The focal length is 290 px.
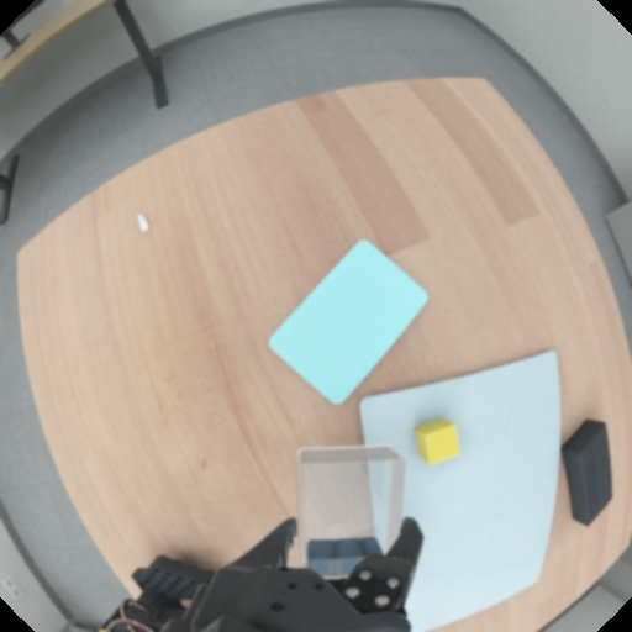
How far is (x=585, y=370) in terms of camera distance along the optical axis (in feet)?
0.69

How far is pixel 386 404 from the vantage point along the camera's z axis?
20.1 centimetres

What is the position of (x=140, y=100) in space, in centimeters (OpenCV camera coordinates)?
(-100.7, -123.3, 112.7)

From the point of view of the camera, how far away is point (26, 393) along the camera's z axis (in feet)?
2.96

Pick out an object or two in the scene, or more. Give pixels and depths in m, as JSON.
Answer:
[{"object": "light cyan rectangle", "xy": [341, 354], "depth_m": 0.208}, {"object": "clear plastic container", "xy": [324, 486], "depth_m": 0.150}, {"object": "yellow cube", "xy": [442, 441], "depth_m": 0.173}, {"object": "black box", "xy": [578, 449], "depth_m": 0.174}]

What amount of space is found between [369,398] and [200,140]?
0.922 ft

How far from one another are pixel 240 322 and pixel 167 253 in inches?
3.54

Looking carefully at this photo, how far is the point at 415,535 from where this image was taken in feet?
0.35

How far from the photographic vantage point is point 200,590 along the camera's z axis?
5.20 inches

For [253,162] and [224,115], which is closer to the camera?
[253,162]

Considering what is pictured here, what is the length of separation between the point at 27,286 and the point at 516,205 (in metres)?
0.54

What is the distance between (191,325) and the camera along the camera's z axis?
212mm

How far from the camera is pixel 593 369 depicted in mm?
210

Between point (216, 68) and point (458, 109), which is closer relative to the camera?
point (458, 109)

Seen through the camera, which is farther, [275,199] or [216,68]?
[216,68]

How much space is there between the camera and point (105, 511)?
0.19m

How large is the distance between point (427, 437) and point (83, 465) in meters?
0.31

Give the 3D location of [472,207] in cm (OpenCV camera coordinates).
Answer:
(14.4, -9.9, 22.9)
